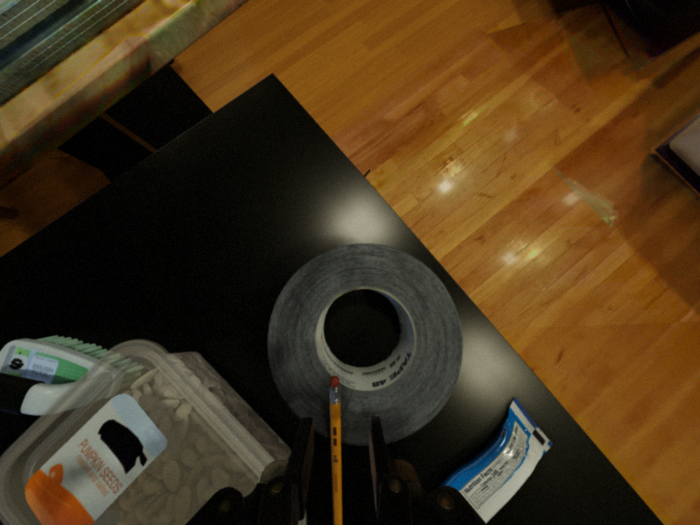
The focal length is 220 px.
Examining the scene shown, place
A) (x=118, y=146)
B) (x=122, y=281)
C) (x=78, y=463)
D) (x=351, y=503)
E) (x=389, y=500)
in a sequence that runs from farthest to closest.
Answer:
(x=118, y=146) → (x=122, y=281) → (x=351, y=503) → (x=78, y=463) → (x=389, y=500)

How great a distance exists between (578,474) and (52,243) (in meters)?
0.572

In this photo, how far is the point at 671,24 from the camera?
0.810 metres

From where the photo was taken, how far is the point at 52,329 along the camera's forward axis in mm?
220

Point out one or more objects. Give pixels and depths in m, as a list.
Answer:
- white blue snack wrapper [497,464]: 0.193 m
- tape roll [418,293]: 0.177 m
- pencil [336,413]: 0.152 m

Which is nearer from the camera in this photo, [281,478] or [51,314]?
[281,478]

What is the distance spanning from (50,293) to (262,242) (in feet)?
0.726

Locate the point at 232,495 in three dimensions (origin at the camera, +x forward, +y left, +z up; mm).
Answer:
(87, 47, -93)

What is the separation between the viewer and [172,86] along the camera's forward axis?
81.4 cm

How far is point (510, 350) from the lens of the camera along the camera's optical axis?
0.219 metres

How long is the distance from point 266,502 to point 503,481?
0.719ft

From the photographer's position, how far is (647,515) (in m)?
0.202

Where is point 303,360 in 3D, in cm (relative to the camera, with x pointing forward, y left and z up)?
(17.1, 3.7, -7.7)

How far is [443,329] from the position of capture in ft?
0.570

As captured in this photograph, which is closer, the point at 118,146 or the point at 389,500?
the point at 389,500

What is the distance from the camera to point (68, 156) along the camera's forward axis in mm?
1006

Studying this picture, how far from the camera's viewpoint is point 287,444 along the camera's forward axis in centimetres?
20.9

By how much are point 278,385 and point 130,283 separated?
0.194m
